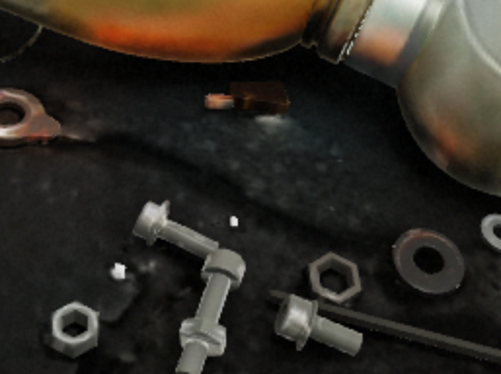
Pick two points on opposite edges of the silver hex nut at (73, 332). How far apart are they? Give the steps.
True size ≈ 1.2 cm
Endpoints: (73, 302), (73, 357)
Size in pixels = 357 - 302 = 55 px
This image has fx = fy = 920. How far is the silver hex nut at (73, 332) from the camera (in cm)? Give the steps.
Depth = focal length × true size / size in pixels = 920 × 1.2 / 55 = 20.1 cm
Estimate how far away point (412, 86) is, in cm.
25.9
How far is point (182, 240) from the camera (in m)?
0.23
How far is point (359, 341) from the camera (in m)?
0.22
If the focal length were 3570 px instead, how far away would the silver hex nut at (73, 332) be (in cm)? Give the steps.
Depth = focal length × true size / size in pixels = 3570 × 1.2 / 55 = 77.9 cm
